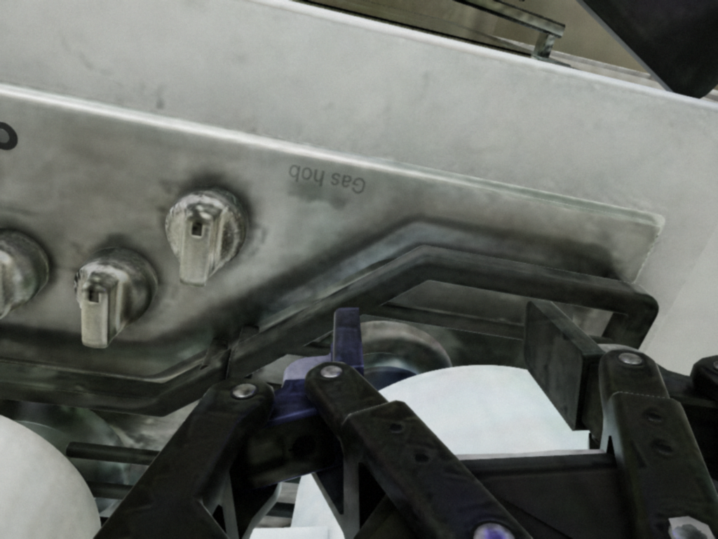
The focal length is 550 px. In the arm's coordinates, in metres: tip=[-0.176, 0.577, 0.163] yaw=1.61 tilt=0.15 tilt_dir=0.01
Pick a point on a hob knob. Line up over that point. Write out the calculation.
Hob knob: at (209, 238)
Going straight down, the gripper lands at: (388, 168)
Error right in the image ≈ -0.096 m
Error up in the image ≈ -0.019 m
Image right, in the arm's axes = (cos(yaw), sin(yaw)) = (cos(1.61), sin(1.61)) = (-0.039, 0.999)
Image up, in the arm's axes = (-sin(yaw), cos(yaw)) = (-0.999, -0.039)
Move = error right × image right + error up × image up = -0.096 × (-0.039, 0.999) + (-0.019) × (-0.999, -0.039) = (0.023, -0.095) m
New position = tip + move = (-0.176, 0.577) + (0.023, -0.095) = (-0.153, 0.482) m
Length of the move = √(0.023² + (-0.095)²) = 0.098 m
Lined up before the move (within 0.02 m)? 0.098 ≥ 0.02, so no
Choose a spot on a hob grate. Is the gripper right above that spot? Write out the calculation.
Hob grate: at (558, 287)
Going straight down, the gripper lands at: (388, 168)
Error right in the image ≈ 0.093 m
Error up in the image ≈ -0.059 m
Image right, in the arm's axes = (cos(yaw), sin(yaw)) = (cos(1.61), sin(1.61)) = (-0.039, 0.999)
Image up, in the arm's axes = (-sin(yaw), cos(yaw)) = (-0.999, -0.039)
Move = error right × image right + error up × image up = 0.093 × (-0.039, 0.999) + (-0.059) × (-0.999, -0.039) = (0.055, 0.095) m
New position = tip + move = (-0.176, 0.577) + (0.055, 0.095) = (-0.121, 0.672) m
Length of the move = √(0.055² + 0.095²) = 0.110 m
Lined up (within 0.02 m)? 0.110 ≥ 0.02, so no
